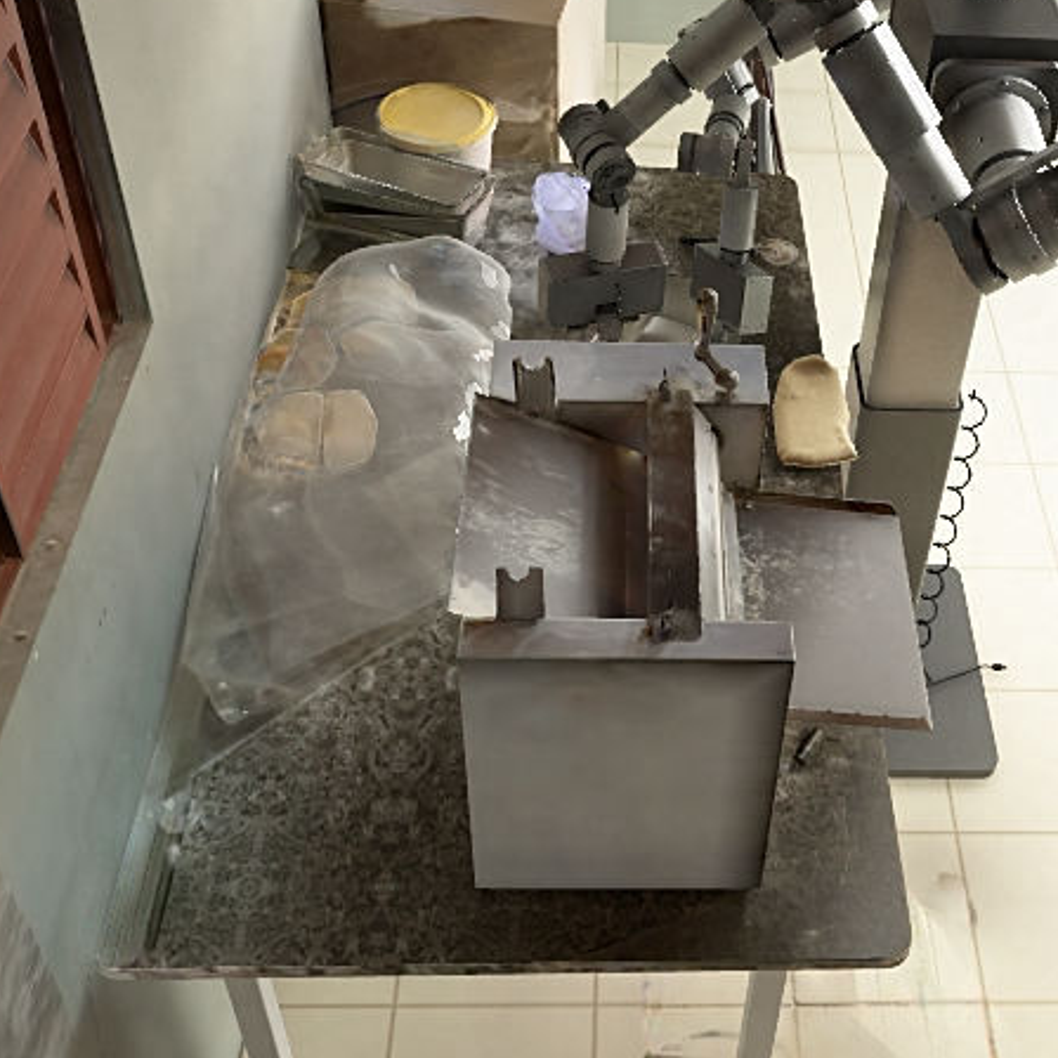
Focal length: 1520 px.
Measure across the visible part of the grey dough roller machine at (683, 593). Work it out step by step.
Actual size ≈ 59.6 cm
Endpoints: (660, 342), (711, 887)
Size in pixels = √((711 - 660)² + (887 - 342)²) = 547 px
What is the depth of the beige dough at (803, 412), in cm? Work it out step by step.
Actual size ≈ 11.2 cm
Endpoints: (775, 418), (847, 405)
Size in pixels = √((847 - 775)² + (418 - 405)²) = 73 px
Distance = focal length × actual size / size in pixels = 1520 × 11.2 / 73 = 233.2 cm
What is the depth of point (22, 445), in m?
1.414
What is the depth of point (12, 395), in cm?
140.8
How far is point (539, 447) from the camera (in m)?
1.626
